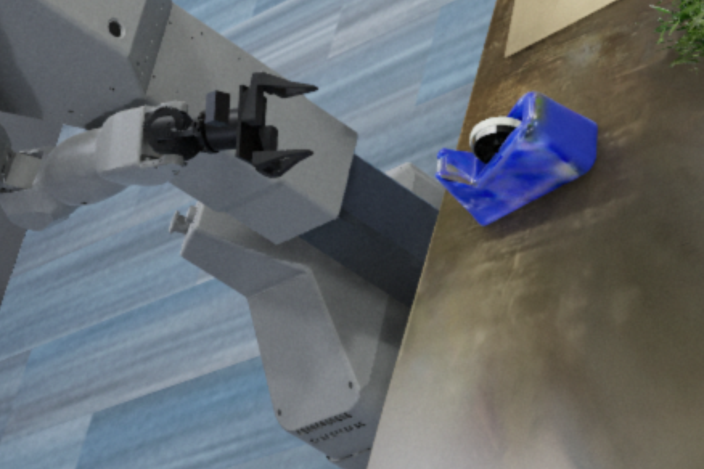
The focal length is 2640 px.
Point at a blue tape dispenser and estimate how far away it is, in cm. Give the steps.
Position in the image: (516, 179)
Endpoints: (455, 198), (583, 115)
Size in pixels = √((583 − 455)² + (198 − 115)²) = 153 px
Real size ≈ 20.2 cm
Distance = focal length × real size / size in pixels = 2640 × 20.2 / 153 = 348.5 cm
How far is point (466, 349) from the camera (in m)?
3.326
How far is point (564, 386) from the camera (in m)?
3.126
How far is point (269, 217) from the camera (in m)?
4.109
